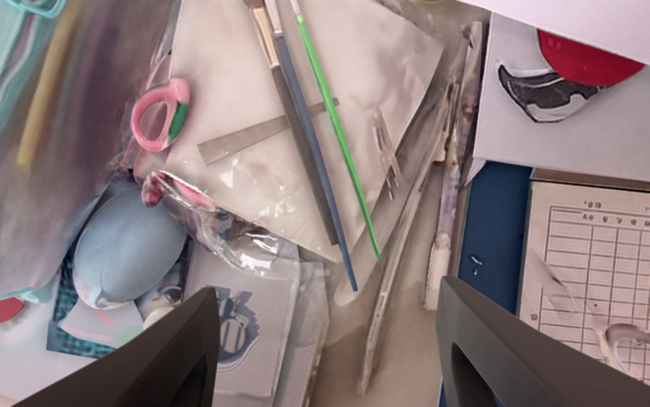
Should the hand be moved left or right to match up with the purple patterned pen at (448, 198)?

Right.

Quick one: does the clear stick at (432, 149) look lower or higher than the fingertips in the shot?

Higher.

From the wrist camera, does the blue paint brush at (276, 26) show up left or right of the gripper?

Left.

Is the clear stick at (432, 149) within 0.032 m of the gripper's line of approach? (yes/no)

No.

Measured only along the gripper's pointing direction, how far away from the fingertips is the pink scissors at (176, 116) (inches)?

5 in.

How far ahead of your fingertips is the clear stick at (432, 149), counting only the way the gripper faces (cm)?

18 cm.

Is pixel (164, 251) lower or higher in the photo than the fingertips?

Higher.

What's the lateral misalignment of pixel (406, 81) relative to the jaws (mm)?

42 mm to the right.

